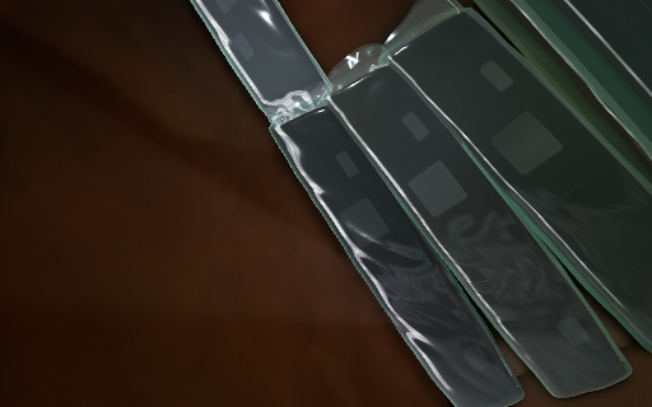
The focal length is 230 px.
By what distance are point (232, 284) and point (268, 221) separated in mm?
44

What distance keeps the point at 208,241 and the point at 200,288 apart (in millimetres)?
17

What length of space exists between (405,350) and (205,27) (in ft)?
1.005

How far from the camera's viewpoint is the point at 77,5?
3.32 inches

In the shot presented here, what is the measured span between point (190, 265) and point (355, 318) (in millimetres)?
106

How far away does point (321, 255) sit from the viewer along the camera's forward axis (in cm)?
15.0

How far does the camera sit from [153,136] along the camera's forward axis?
82 mm

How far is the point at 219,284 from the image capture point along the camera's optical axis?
0.238 feet

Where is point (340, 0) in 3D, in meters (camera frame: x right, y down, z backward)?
(0.011, -0.157, -0.180)

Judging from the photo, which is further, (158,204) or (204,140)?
(204,140)

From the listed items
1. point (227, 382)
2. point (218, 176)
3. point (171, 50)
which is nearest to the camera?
point (227, 382)

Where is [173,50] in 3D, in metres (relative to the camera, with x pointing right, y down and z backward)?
(-0.083, -0.084, -0.127)

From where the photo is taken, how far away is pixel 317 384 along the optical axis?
0.084 metres

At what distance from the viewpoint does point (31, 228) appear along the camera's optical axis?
44 millimetres

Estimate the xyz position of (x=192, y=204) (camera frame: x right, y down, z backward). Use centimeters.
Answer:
(-4.7, 0.0, -8.1)

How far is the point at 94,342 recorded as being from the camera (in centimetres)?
4.3

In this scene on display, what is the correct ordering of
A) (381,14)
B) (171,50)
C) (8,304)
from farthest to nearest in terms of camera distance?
(381,14)
(171,50)
(8,304)

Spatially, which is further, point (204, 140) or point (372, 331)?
point (372, 331)

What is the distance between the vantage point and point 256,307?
0.262 feet

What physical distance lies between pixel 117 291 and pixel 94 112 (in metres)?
0.054

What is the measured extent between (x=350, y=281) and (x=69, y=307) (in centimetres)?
14.5

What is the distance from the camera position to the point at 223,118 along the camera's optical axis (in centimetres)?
13.5

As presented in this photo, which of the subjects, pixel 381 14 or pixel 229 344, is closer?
pixel 229 344
